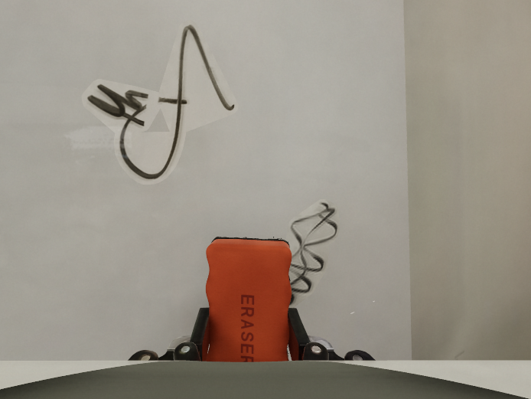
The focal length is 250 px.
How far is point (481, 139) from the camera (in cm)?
50.2
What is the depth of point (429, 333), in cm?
44.2
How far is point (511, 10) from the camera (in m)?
0.542
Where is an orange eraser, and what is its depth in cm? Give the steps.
Position in the image: (259, 326)
Endpoints: (207, 299), (290, 299)
Apparent size = 290 - 207 = 83 px
Physical size ~ 5.4 cm
Depth = focal length * physical size / apparent size = 250 * 5.4 / 83 = 16.3 cm
